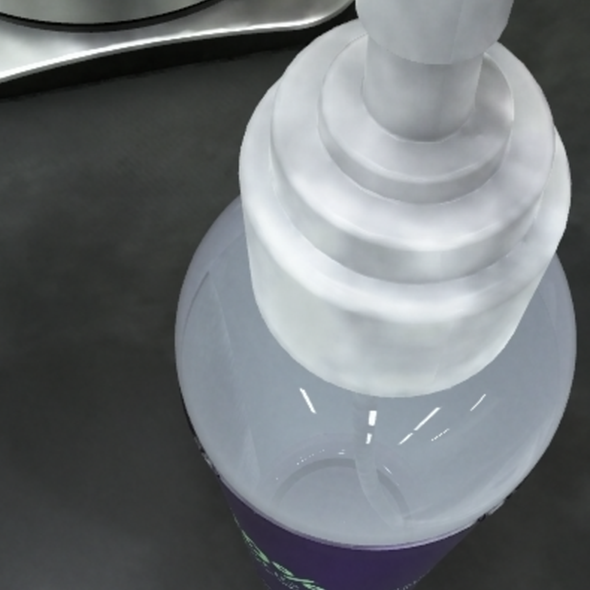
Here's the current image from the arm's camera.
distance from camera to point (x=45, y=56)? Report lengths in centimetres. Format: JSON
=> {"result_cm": 27.6}
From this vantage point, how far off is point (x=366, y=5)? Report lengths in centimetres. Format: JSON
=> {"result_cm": 4.9}
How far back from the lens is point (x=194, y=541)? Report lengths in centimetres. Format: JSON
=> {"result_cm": 22.5}
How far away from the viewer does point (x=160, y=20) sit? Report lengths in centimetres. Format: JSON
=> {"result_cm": 27.6}
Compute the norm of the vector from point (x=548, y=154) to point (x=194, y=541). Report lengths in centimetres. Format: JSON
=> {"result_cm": 18.6}
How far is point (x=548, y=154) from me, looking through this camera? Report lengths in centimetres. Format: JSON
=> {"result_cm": 6.1}
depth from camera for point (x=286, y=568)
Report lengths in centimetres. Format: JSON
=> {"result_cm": 13.7}
